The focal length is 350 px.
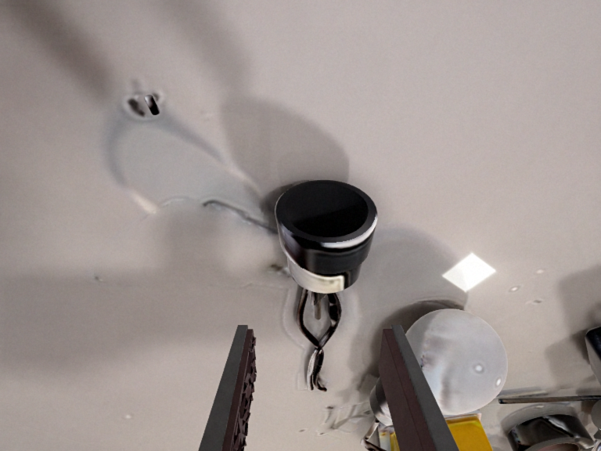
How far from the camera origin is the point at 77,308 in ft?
0.708

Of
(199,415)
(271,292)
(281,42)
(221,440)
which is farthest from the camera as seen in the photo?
(199,415)

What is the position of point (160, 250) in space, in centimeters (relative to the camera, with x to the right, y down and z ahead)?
(-7.5, 1.4, 19.1)

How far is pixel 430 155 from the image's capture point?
0.534 feet

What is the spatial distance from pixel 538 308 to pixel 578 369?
0.094 m

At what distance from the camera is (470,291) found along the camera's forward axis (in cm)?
21.7

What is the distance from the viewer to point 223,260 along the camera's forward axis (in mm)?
196

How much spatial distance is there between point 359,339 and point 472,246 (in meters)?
0.098

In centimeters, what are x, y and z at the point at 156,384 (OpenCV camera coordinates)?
(-10.9, 11.9, 26.7)

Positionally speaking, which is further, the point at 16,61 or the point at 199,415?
the point at 199,415

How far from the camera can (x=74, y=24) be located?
0.420ft

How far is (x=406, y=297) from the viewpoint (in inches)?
8.62

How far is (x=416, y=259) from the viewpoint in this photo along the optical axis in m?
0.200

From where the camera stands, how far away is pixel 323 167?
165mm

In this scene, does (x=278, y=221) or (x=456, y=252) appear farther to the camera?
(x=456, y=252)

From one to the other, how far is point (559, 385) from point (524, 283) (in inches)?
5.50

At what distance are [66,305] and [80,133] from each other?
0.117 m
